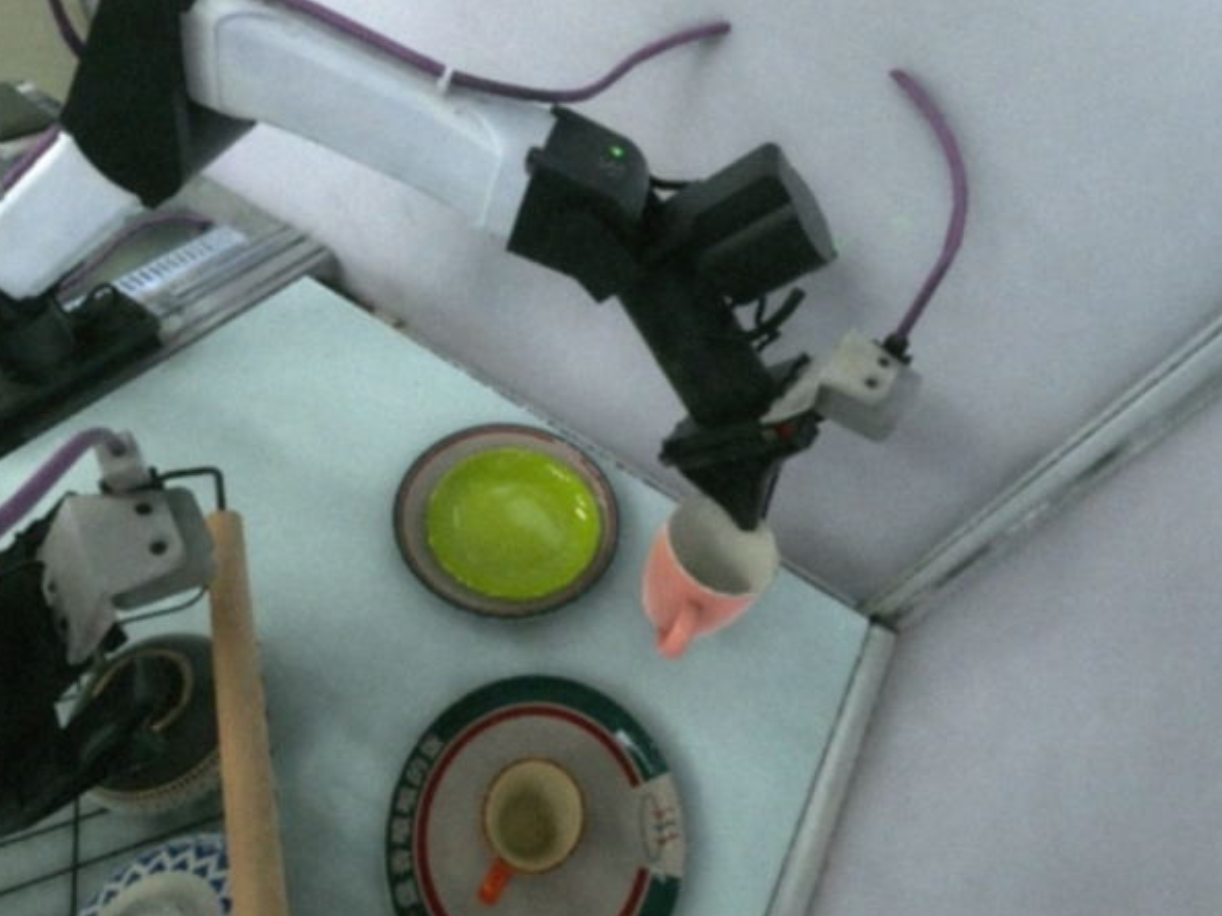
teleop here, will the bright green plate @ (522, 503) fit between the pads at 80mm open? Write 1 for yes and 0 for no.
0

Please compute the straight-line distance between the bright green plate @ (522, 503) and the plate @ (422, 491).
Roughly 90mm.

Of the plate @ (422, 491) and the orange mug @ (526, 828), which one is farther from the camera?
The plate is deeper.

